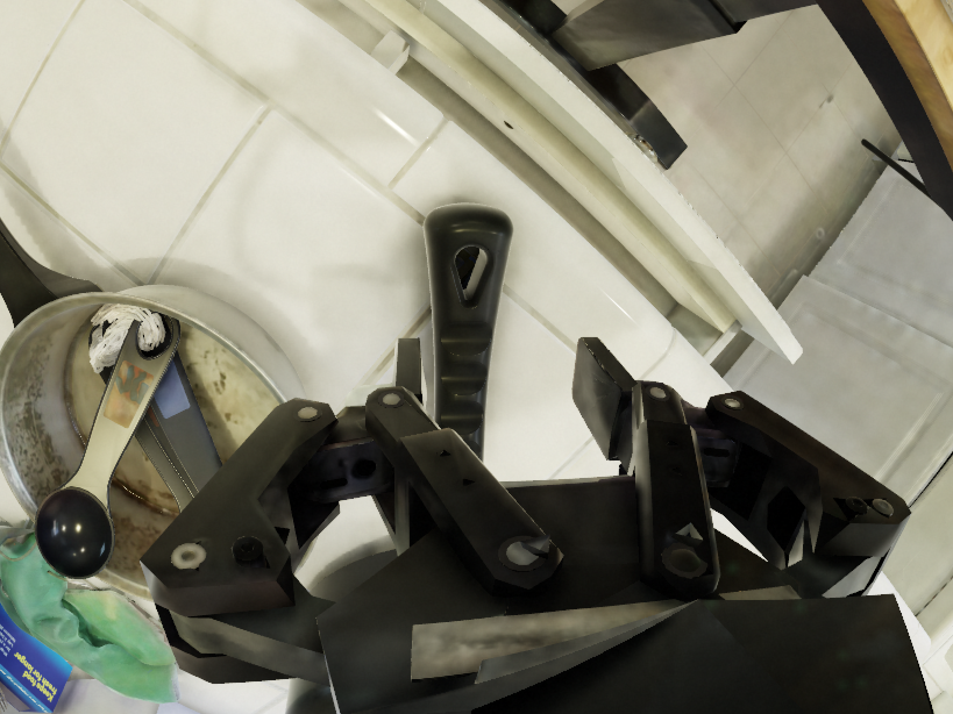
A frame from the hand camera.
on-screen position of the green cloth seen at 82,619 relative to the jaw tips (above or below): below
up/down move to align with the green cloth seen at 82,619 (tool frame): 241 mm down
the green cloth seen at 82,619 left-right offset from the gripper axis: 267 mm left
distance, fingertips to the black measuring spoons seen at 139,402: 160 mm
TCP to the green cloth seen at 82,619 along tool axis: 68 mm
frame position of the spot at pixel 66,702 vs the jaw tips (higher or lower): lower
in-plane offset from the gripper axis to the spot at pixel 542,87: 45 mm right, 93 mm up
